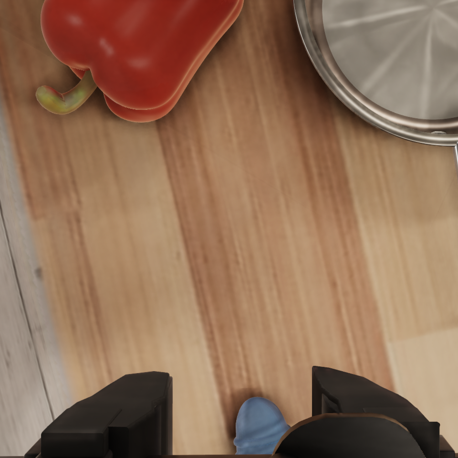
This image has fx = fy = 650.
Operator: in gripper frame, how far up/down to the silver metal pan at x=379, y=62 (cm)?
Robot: 10.0 cm up
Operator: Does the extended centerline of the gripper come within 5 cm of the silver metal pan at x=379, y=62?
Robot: no
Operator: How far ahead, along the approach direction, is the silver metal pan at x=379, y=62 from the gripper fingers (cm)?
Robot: 6.4 cm
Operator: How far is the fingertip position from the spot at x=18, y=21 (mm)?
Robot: 154 mm
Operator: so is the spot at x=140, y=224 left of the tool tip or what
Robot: yes
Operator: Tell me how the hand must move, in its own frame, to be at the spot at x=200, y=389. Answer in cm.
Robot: 1.7 cm to the left, then 1.3 cm down, then 6.3 cm forward
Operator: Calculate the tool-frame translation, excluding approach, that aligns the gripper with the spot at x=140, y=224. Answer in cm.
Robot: 3.8 cm to the left, then 4.5 cm up
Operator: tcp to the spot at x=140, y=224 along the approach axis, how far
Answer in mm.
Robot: 64 mm
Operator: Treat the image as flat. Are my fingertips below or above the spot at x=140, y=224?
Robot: below
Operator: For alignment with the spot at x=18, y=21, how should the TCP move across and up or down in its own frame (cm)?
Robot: 7.9 cm to the left, then 11.5 cm up
